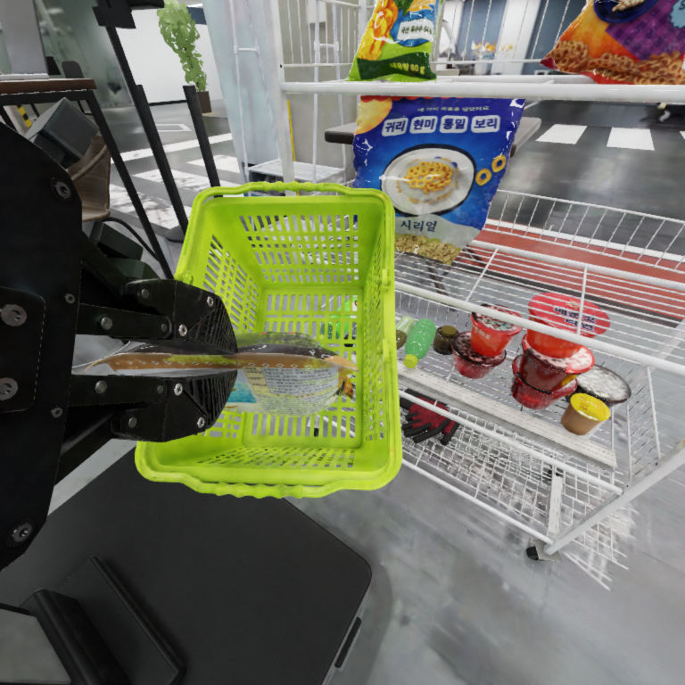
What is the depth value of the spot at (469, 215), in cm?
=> about 53.2 cm
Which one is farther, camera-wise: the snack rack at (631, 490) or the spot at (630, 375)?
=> the spot at (630, 375)
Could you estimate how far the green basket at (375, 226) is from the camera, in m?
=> about 0.429 m
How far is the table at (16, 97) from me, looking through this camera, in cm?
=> about 90.7 cm
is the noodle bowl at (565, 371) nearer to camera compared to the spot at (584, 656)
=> yes
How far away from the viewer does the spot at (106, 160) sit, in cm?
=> about 155.4 cm
